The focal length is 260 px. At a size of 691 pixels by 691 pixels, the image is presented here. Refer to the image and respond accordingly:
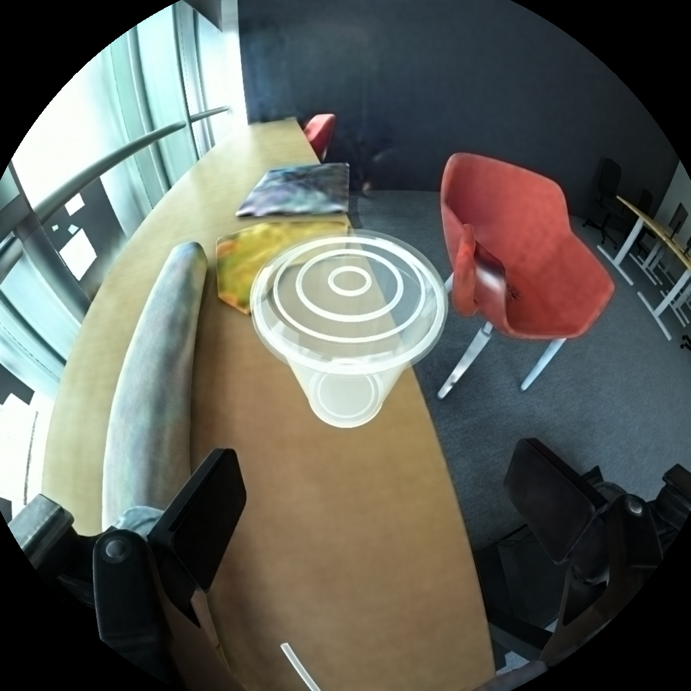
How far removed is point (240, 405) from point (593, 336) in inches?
76.62

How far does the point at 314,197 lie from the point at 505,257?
31.59 inches

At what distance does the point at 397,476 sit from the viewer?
180 mm

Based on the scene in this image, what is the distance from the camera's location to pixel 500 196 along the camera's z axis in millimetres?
709

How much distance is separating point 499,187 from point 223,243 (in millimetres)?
881

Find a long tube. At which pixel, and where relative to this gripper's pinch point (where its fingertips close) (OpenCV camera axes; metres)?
(152, 468), offset (-0.144, 0.049, 0.052)

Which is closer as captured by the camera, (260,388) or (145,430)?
(145,430)

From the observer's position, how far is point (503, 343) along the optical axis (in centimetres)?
112.0

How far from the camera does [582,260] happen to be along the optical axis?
632 mm

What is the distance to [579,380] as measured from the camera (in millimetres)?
991

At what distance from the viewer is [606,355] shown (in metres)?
1.082

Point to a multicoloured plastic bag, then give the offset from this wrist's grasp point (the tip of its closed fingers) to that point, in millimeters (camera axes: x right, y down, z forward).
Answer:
(328, 184), offset (-46, -357, 376)

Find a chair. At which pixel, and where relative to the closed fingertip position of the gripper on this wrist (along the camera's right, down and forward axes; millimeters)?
[505,229], offset (585, -467, 710)

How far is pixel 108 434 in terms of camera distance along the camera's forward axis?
13.6 centimetres

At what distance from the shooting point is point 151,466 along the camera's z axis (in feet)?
0.440

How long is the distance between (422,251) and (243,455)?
62.74 inches

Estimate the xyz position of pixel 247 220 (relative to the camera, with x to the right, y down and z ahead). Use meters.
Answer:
(-0.169, -0.214, 0.397)

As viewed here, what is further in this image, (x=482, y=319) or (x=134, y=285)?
(x=482, y=319)

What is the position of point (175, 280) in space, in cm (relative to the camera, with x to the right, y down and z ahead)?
(-18.4, -7.0, 23.8)

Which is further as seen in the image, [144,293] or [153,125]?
[153,125]
